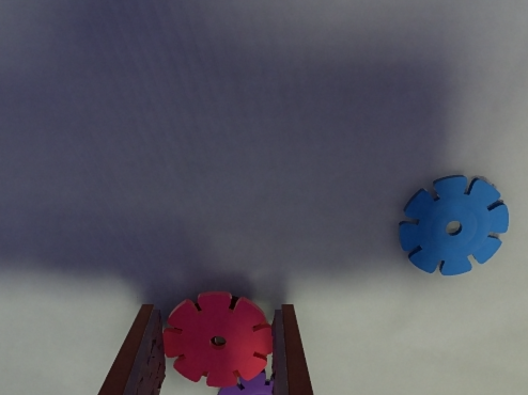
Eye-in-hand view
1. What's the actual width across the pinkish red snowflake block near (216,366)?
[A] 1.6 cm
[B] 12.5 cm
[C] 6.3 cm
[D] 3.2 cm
D
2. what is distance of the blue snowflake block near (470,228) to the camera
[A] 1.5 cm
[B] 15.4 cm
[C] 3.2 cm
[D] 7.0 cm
B
